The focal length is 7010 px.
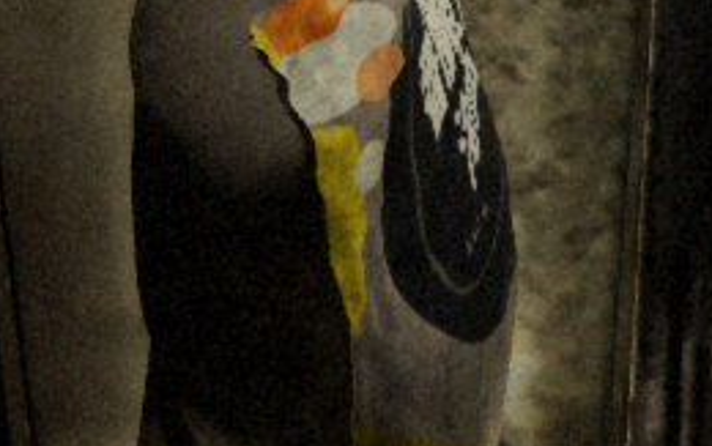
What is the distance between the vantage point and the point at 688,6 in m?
2.083

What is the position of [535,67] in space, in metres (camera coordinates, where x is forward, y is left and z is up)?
(2.171, -0.056, 0.048)

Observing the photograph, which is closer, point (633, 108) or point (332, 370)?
point (332, 370)

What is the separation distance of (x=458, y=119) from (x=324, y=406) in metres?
0.086

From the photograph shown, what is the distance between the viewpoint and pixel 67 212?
188.4 cm

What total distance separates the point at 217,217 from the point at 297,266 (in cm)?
3.5

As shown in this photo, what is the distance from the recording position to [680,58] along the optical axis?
206.7 centimetres

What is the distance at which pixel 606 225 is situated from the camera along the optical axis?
2.119 metres

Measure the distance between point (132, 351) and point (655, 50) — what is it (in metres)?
0.182

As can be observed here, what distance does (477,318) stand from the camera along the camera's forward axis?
1.934 metres

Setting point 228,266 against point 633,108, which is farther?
point 633,108

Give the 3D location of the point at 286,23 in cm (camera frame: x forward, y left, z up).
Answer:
(179.5, 1.8, 5.1)

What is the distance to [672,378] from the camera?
1.972m

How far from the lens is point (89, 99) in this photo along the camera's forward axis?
1.928 metres

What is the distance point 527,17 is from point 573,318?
0.135m

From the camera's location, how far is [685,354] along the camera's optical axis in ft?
6.493

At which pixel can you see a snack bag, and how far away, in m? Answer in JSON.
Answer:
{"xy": [261, 20], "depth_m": 1.787}
